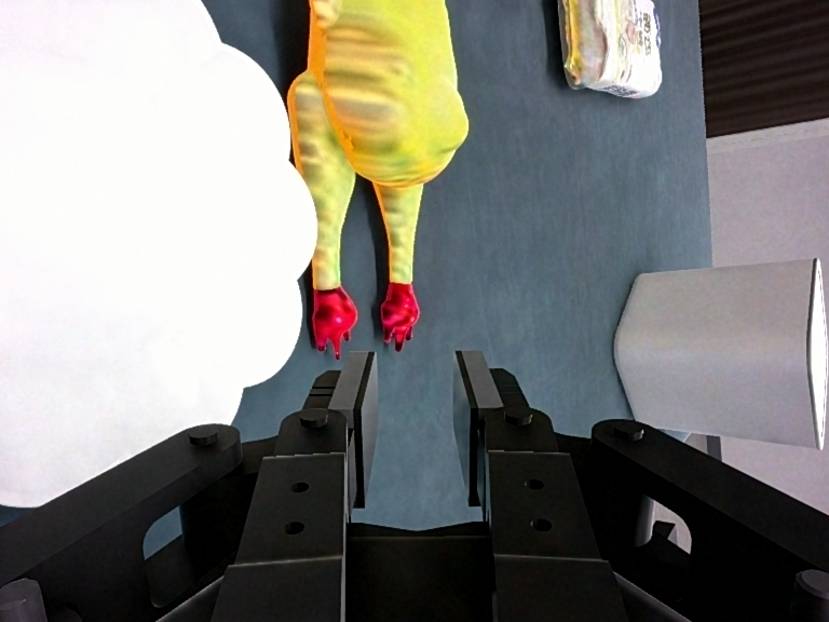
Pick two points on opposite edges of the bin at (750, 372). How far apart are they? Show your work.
Actual size ≈ 16.0 cm
Opposite edges: (721, 266), (721, 435)
Apparent size = 435 - 266 = 169 px
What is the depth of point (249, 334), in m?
0.240
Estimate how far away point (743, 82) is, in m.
1.117
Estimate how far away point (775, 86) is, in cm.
109.8
